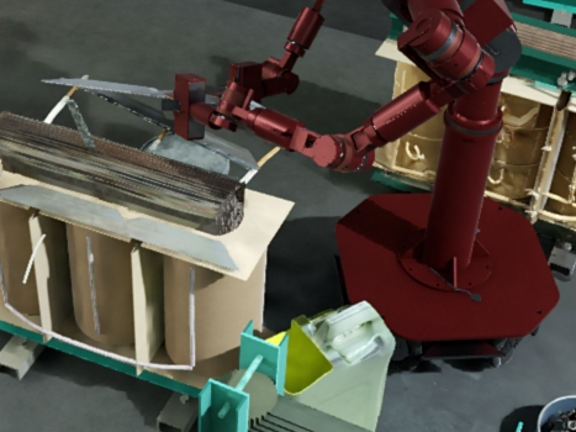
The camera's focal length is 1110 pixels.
The depth of point column 454, row 31 is 2.03 metres.
The depth of point column 45, row 264 is 2.67 metres.
The depth of point column 73, row 263 is 2.69 metres.
